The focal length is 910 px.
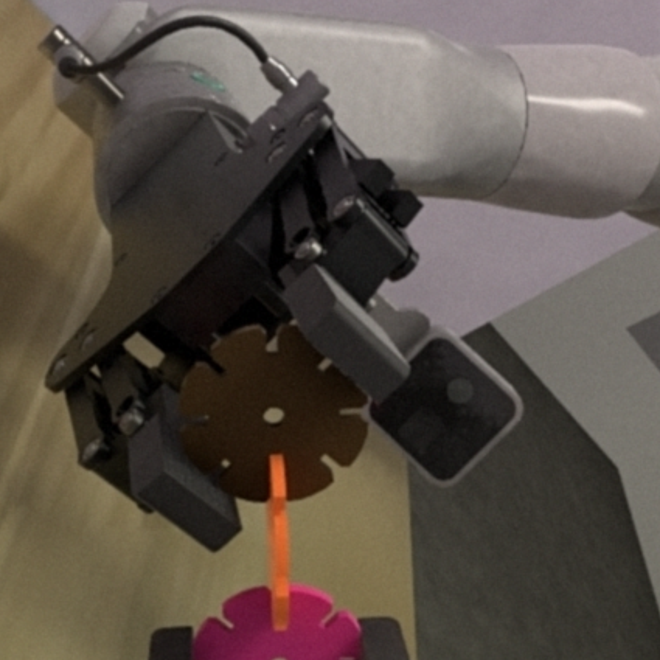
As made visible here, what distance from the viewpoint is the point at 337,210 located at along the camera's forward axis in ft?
0.535

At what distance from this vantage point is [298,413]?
0.154m

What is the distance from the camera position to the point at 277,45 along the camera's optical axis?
347 mm

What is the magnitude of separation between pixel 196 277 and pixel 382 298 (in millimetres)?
143

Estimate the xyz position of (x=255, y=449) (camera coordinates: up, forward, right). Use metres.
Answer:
(-0.020, 0.155, -0.013)

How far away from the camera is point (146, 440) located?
0.510ft

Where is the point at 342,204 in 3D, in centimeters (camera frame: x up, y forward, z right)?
(2.2, 16.2, 0.2)

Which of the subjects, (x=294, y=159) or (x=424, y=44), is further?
(x=424, y=44)

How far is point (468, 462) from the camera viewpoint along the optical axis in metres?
0.317

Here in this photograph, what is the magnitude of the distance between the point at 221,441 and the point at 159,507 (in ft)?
0.050

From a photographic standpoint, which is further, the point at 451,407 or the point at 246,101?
the point at 246,101

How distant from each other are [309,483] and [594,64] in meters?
0.359

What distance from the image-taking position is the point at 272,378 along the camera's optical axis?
151 mm

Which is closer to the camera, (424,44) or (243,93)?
(243,93)

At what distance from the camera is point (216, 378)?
150mm

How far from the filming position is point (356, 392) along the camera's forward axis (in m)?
0.154

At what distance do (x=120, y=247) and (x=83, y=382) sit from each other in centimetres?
5.0
